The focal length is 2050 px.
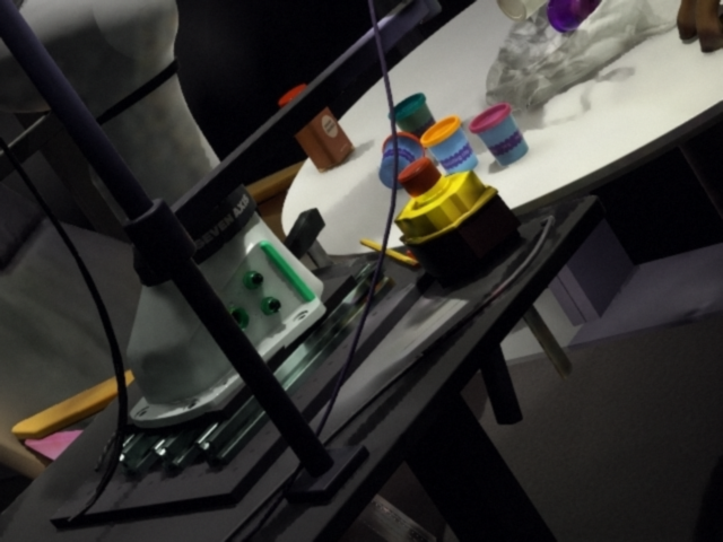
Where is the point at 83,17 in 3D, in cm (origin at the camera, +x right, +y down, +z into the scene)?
(-24.1, -22.0, 178.1)

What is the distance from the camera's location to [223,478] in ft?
5.923

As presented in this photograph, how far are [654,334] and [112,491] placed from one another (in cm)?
175.1

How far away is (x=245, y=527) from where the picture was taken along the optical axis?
5.630 ft

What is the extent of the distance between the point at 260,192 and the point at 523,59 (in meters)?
1.142

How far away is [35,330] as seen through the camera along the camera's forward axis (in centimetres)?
341.5

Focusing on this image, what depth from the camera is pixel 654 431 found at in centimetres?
320.8

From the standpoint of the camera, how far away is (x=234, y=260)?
1895 millimetres

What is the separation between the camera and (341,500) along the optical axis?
1650mm

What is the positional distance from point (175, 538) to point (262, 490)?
9.1 centimetres

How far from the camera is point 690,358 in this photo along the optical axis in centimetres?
336.3

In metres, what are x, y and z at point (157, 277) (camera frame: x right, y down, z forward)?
(-0.188, 0.006, 1.898)

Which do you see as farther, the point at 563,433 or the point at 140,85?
the point at 563,433

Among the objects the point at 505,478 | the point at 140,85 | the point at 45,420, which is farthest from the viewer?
the point at 45,420

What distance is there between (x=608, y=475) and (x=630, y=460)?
43 mm

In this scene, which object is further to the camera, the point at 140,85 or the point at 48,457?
the point at 48,457

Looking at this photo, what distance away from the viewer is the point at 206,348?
1870 millimetres
